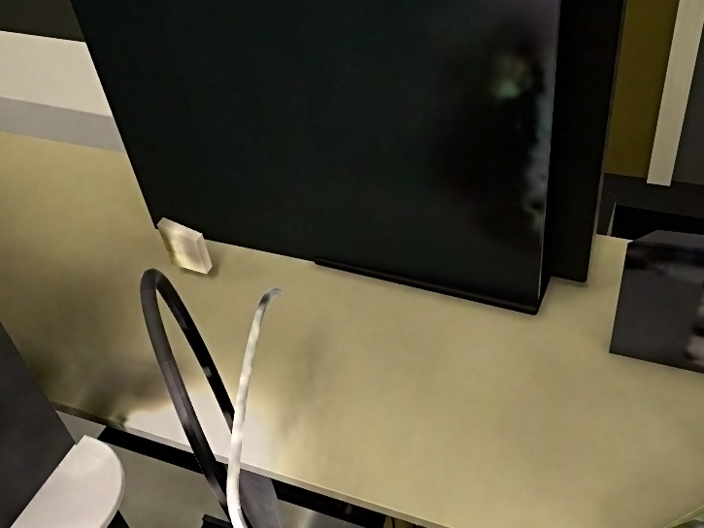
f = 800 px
Which one is less deep in the scene, point column 636, row 520 or point column 278, row 177?
point column 636, row 520
Need depth of point column 464, row 130 from the camera. No need to be exact.
24 in
So how far is point column 278, row 177 from point column 472, row 489? No need to be exact.
12 in
What's the range from the camera to point column 386, row 186? No need to be exact.
26 in
What's the camera's distance to point column 585, row 350? No need to be exact.
26 in
How long would a straight line from point column 386, row 186 to point column 464, row 130 be? No need to be exact.
4 in
What's the distance to point column 472, row 489 from the camera position? No need to be exact.
23 in
Give me the range from the camera to point column 568, row 495. No need to be exact.
23 in
